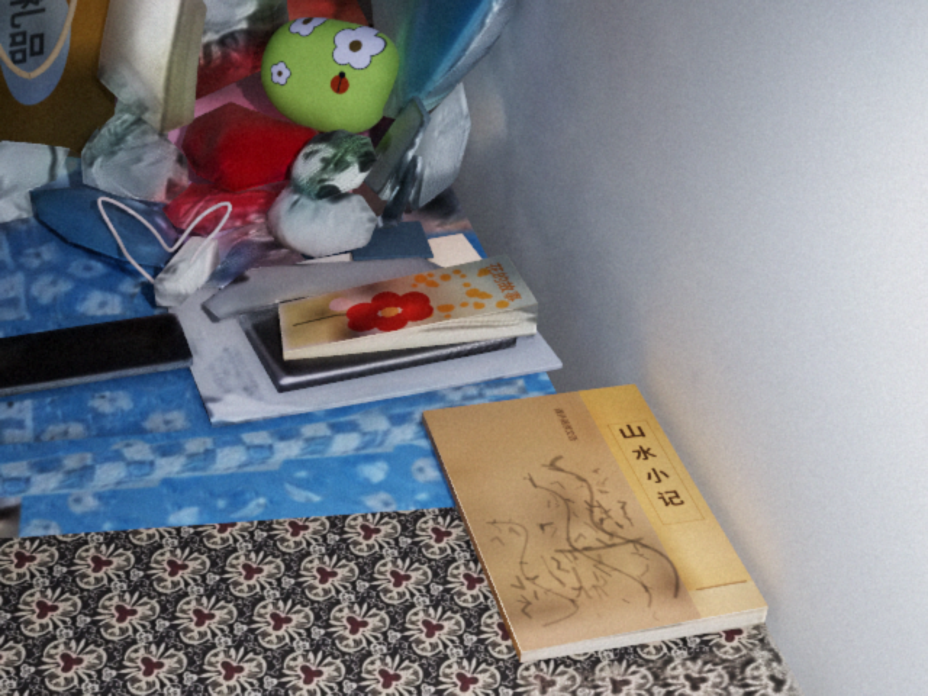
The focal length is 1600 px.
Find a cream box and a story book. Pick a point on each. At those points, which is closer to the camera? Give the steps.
Cream box: pixel (138, 73), depth ≈ 144.4 cm
Story book: pixel (353, 321), depth ≈ 127.1 cm
Compare the depths: 127.1 < 144.4
Closer to the camera: story book
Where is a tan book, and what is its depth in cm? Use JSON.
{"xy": [624, 505], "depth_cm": 112.4}
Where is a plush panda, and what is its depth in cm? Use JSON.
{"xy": [319, 202], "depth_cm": 138.2}
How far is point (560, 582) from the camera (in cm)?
106.2
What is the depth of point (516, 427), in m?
1.192
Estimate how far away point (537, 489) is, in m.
1.136
